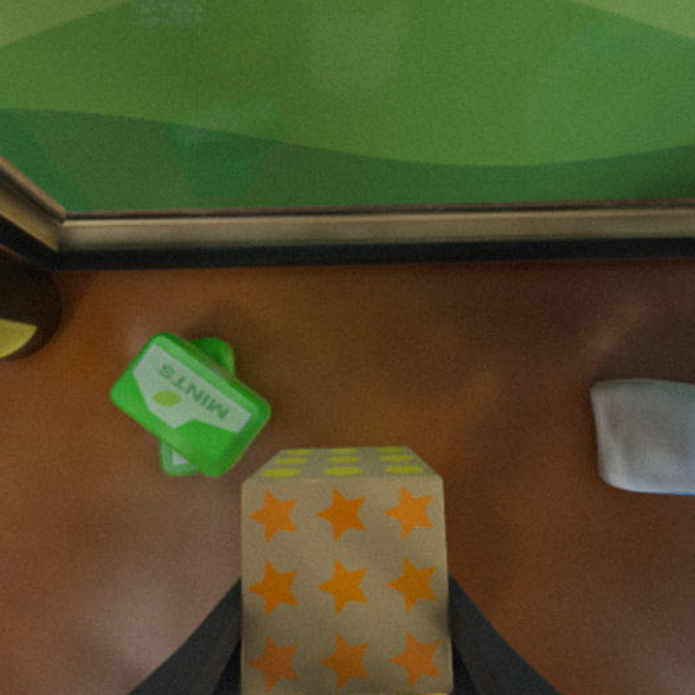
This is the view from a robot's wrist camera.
Checking: how far is the spot at pixel (638, 435) from my camera right now (m)?
approximately 0.196 m
nearer the camera? the patterned cube located at (370, 560) or the small green box located at (218, 400)
the patterned cube
how far is the small green box located at (218, 400) from the spot at pixel (123, 228) in real life
Measure in m.
approximately 0.133 m
